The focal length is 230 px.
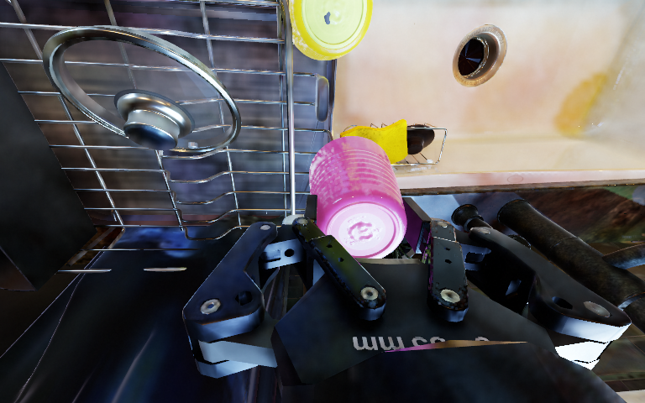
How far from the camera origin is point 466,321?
7.2 cm

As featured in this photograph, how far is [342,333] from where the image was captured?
6.8 cm

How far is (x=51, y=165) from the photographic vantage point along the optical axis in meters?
0.290

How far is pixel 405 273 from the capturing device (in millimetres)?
93

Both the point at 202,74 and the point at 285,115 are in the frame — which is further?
the point at 285,115

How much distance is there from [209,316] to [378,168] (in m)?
0.127

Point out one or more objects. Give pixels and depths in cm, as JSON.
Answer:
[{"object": "faucet spout", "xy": [620, 259], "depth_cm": 29.0}, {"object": "pot lid", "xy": [123, 91], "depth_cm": 19.9}, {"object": "sink drain strainer", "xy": [488, 45], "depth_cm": 53.0}, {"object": "sink side sprayer", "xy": [470, 212], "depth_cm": 41.7}]

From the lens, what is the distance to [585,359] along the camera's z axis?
7.8cm

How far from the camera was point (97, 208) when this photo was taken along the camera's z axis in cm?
33.5

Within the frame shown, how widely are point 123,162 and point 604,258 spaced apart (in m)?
0.675

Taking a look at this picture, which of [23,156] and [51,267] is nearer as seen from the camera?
[23,156]

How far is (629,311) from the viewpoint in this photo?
269 millimetres

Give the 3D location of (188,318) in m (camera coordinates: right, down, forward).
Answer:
(-0.039, 0.034, 0.068)

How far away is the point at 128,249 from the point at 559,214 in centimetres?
74.8

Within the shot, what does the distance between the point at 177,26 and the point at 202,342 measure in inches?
13.37

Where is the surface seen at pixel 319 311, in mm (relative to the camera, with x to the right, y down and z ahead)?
(-1, 35, 75)

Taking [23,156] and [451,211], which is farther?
[451,211]

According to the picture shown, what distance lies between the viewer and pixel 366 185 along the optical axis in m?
0.137
